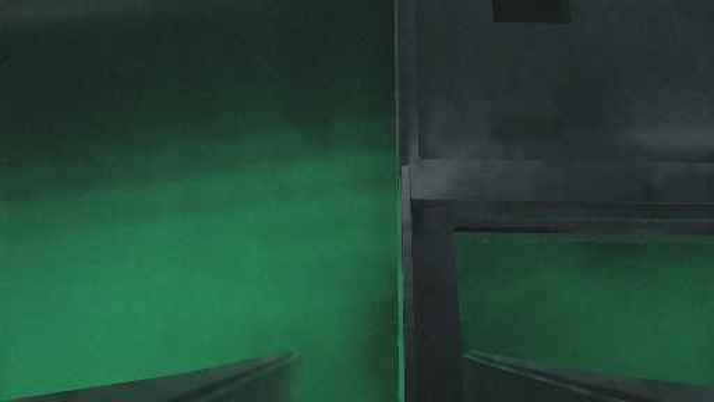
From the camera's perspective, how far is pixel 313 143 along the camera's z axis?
4.91 inches

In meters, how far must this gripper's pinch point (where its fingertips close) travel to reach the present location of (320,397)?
0.023

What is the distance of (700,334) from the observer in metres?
0.113

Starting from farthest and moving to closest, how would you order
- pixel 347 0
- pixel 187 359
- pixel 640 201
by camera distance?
pixel 347 0, pixel 187 359, pixel 640 201

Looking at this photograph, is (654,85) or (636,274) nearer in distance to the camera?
(654,85)

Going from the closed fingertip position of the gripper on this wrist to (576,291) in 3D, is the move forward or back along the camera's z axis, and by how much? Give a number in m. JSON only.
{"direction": "forward", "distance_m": 0.024}

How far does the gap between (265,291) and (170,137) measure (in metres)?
0.038

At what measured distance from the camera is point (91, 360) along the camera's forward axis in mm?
113

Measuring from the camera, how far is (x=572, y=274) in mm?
117

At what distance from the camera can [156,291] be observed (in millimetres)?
116

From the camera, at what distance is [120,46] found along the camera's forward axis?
13.1 centimetres

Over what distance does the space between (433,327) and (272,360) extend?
0.020 m

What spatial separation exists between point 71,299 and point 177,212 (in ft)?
0.083

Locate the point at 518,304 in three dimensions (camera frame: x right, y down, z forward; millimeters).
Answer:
(30, 19, 115)

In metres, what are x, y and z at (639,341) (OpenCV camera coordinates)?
(0.052, 0.026, 0.113)

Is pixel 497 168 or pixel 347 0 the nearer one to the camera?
pixel 497 168

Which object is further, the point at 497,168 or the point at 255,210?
the point at 255,210

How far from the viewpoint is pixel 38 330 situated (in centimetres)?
11.4

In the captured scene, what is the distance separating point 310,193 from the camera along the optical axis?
0.122 m

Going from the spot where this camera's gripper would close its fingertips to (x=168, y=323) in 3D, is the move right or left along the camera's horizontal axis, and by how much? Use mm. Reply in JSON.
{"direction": "left", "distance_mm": 39}

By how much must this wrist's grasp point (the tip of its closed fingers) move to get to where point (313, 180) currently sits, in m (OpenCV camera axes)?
(-0.012, -0.030, 0.031)

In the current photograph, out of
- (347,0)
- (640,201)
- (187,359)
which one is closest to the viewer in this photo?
(640,201)

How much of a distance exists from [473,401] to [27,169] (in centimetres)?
9.9

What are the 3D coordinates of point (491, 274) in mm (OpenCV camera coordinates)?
(26, 14, 117)

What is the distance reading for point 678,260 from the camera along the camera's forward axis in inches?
4.62

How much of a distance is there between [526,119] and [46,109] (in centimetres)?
9.7

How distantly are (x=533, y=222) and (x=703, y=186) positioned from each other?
2.6 cm
